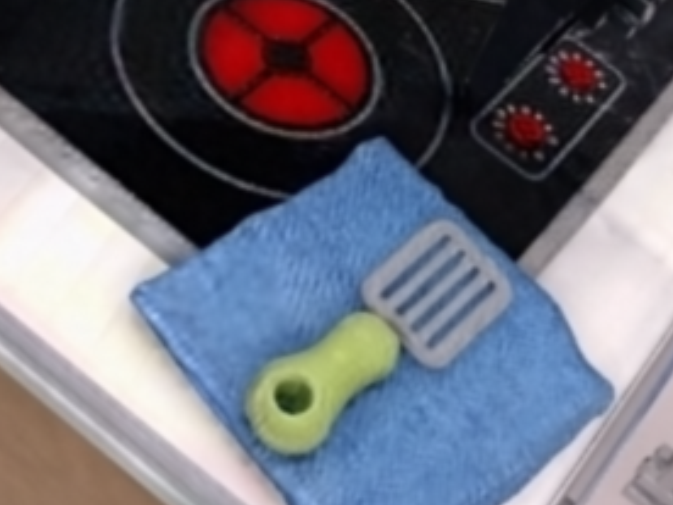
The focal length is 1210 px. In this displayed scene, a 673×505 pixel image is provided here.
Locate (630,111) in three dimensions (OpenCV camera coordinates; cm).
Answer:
(10.0, -4.7, 41.5)

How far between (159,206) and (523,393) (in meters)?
0.114

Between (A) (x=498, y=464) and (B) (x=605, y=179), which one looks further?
(B) (x=605, y=179)

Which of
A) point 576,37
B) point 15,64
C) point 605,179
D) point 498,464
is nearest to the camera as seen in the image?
point 498,464

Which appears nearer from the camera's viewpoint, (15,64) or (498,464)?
(498,464)

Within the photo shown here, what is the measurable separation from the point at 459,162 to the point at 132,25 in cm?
10.7

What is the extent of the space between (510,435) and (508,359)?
0.071 feet

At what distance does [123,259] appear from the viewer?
329 millimetres

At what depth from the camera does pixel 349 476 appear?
30.1cm

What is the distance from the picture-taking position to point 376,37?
1.309 ft

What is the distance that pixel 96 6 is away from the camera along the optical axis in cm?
37.2

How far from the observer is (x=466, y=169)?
1.243 feet

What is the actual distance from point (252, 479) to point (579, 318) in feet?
0.388

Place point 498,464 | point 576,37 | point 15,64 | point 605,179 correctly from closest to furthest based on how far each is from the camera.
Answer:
point 498,464
point 15,64
point 605,179
point 576,37

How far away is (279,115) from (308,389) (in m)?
0.105

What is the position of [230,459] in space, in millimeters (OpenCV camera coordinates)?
(-27, 53, 305)

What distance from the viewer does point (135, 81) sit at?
36.0 centimetres

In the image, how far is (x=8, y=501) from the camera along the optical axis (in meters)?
0.442

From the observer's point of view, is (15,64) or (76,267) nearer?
(76,267)

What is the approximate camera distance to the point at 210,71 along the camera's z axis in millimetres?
370

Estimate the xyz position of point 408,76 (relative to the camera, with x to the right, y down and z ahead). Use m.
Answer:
(0.023, -0.056, 0.394)

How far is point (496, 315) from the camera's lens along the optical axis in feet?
1.111
